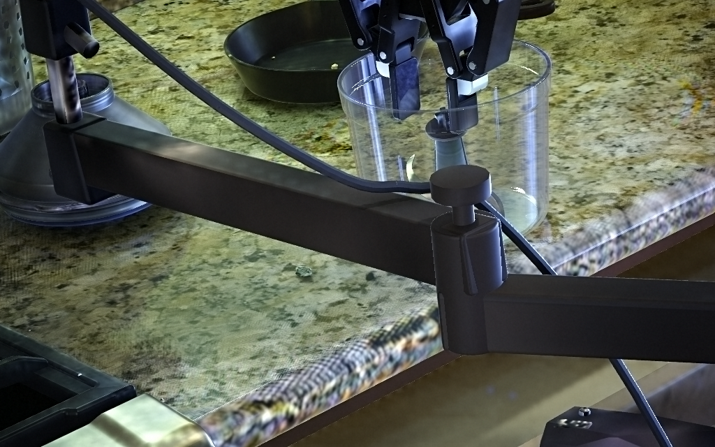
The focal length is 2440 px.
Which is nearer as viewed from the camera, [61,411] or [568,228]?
[61,411]

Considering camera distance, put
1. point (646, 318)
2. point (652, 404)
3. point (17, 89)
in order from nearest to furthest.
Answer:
point (646, 318)
point (652, 404)
point (17, 89)

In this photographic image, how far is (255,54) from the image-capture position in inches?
74.66

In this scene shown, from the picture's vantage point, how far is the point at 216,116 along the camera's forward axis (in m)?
1.813

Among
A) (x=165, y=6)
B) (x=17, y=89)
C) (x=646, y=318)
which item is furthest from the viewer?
(x=165, y=6)

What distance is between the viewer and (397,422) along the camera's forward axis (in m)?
1.638

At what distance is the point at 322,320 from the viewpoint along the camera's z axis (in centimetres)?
147.8

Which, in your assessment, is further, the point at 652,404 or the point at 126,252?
the point at 126,252

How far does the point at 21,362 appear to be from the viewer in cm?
139.9

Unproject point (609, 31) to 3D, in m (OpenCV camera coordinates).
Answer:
(0.196, -0.148, 1.894)

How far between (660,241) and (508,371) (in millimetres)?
139

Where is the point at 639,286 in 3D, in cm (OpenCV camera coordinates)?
(10.1, 2.2, 87.9)

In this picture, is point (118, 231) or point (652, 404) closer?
point (652, 404)

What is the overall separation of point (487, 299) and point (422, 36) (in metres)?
0.957

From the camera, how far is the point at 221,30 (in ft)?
6.538

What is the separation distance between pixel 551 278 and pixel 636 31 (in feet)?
3.347

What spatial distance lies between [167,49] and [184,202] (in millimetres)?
973

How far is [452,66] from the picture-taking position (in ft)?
4.958

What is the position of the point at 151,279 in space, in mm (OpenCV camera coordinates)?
(-131, 36, 1559)

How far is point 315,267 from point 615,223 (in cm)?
19.7

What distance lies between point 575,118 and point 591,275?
0.525 ft

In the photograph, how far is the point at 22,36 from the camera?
1.822 metres

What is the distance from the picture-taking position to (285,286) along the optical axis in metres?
1.528
